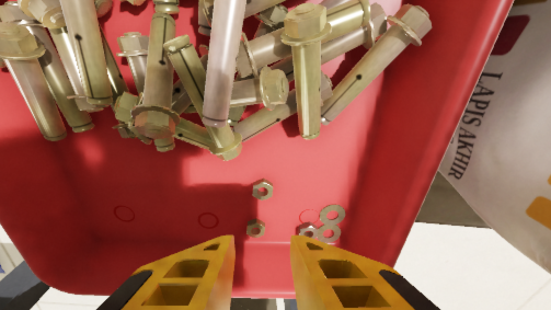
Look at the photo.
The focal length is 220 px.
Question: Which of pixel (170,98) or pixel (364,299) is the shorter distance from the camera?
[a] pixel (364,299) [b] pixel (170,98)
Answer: [a]

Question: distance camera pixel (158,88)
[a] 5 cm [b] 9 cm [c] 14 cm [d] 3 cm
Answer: [b]

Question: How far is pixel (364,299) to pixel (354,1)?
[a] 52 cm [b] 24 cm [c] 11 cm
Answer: [c]

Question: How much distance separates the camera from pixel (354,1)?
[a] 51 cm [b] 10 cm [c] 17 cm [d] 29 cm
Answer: [b]

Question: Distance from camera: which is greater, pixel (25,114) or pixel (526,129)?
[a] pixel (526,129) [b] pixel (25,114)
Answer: [a]

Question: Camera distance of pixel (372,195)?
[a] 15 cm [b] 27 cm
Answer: [a]

